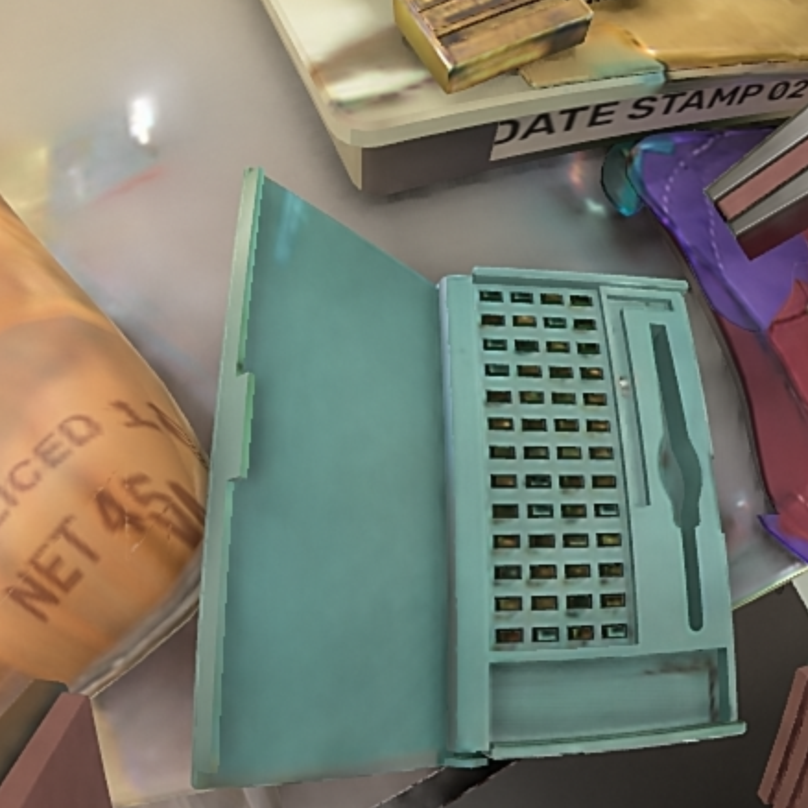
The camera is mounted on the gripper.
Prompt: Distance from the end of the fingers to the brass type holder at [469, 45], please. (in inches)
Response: 5.2 inches

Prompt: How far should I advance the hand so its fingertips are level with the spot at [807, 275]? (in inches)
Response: 4.7 inches

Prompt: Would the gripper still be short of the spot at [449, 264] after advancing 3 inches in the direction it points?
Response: Yes

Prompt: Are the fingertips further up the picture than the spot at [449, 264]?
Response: No

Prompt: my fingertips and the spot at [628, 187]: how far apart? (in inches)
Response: 7.2 inches

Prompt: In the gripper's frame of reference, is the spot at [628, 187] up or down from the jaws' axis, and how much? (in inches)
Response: 3.4 inches up

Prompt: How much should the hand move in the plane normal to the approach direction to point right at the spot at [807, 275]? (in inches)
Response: 5.3 inches right and 2.4 inches up

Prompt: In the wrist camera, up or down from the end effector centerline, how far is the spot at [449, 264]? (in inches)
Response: 2.3 inches up

